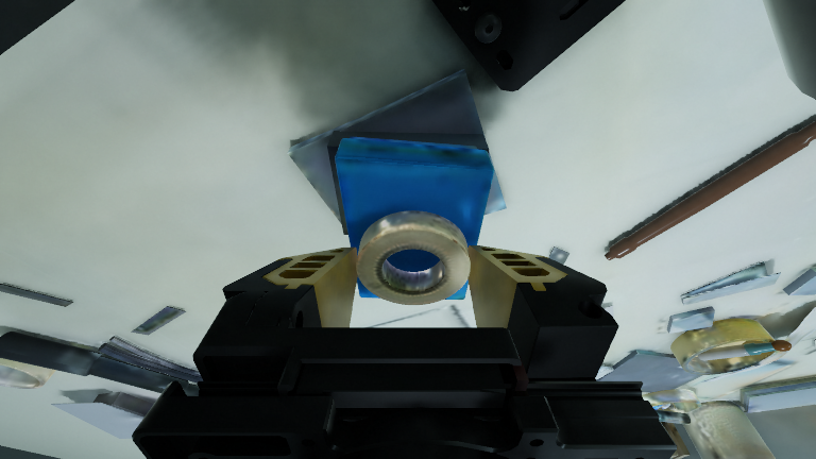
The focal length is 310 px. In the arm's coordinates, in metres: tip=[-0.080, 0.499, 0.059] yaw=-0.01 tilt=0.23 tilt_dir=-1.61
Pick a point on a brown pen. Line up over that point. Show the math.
Brown pen: at (776, 155)
Spot straight below the gripper: (413, 243)
Gap right in the picture ~ 0.225 m
Gap up in the picture ~ 0.019 m
Picture right, in the arm's axes = (cos(yaw), sin(yaw)) = (cos(-0.01), sin(-0.01)) = (1.000, -0.010)
Picture up, in the arm's axes = (-sin(yaw), cos(yaw)) = (0.010, 1.000)
Move = gap right * picture right + gap up * picture up = 0.225 * (1.000, -0.010) + 0.019 * (0.010, 1.000) = (0.225, 0.017) m
Goal = tip + move = (-0.080, 0.499) + (0.225, 0.017) = (0.145, 0.516) m
Length of the move = sqrt(0.225**2 + 0.017**2) = 0.226 m
Lined up to begin with (within 0.02 m)? 0.226 >= 0.02, so no
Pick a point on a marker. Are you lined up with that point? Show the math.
Marker: at (726, 352)
Spot straight below the gripper: (413, 243)
Gap right in the picture ~ 0.346 m
Gap up in the picture ~ -0.214 m
Picture right, in the arm's axes = (cos(yaw), sin(yaw)) = (cos(-0.01), sin(-0.01)) = (1.000, -0.010)
Picture up, in the arm's axes = (-sin(yaw), cos(yaw)) = (0.010, 1.000)
Move = gap right * picture right + gap up * picture up = 0.346 * (1.000, -0.010) + (-0.214) * (0.010, 1.000) = (0.344, -0.217) m
Goal = tip + move = (-0.080, 0.499) + (0.344, -0.217) = (0.264, 0.282) m
Length of the move = sqrt(0.344**2 + (-0.217)**2) = 0.407 m
Lined up (within 0.02 m)? 0.407 >= 0.02, so no
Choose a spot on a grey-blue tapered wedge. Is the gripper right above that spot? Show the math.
Grey-blue tapered wedge: at (736, 283)
Spot straight below the gripper: (413, 243)
Gap right in the picture ~ 0.302 m
Gap up in the picture ~ -0.116 m
Picture right, in the arm's axes = (cos(yaw), sin(yaw)) = (cos(-0.01), sin(-0.01)) = (1.000, -0.010)
Picture up, in the arm's axes = (-sin(yaw), cos(yaw)) = (0.010, 1.000)
Move = gap right * picture right + gap up * picture up = 0.302 * (1.000, -0.010) + (-0.116) * (0.010, 1.000) = (0.301, -0.119) m
Goal = tip + move = (-0.080, 0.499) + (0.301, -0.119) = (0.221, 0.380) m
Length of the move = sqrt(0.301**2 + (-0.119)**2) = 0.324 m
Lined up (within 0.02 m)? 0.324 >= 0.02, so no
